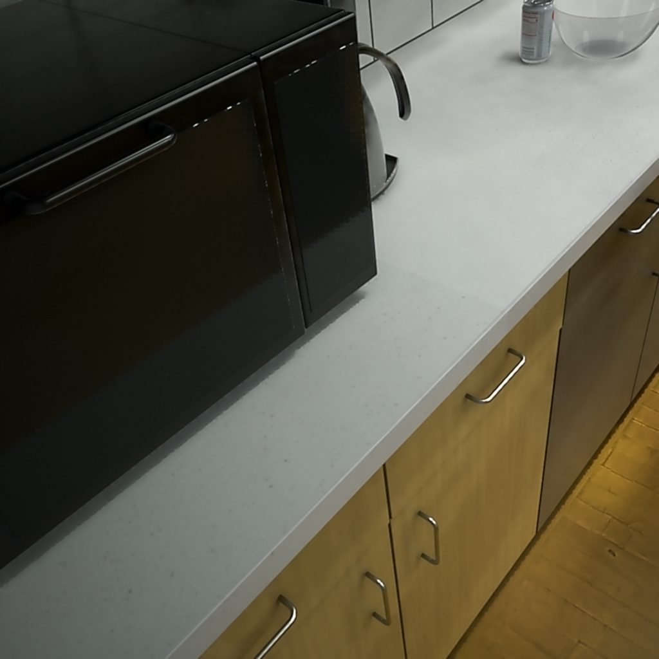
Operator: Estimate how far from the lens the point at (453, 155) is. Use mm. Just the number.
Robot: 1082
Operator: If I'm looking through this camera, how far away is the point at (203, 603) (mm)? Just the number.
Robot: 568
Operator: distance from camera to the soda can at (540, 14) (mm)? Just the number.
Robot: 1248
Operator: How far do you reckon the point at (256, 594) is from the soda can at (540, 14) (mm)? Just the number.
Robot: 1116
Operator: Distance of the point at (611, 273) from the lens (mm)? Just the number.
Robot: 1141
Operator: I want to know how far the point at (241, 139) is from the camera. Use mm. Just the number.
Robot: 595
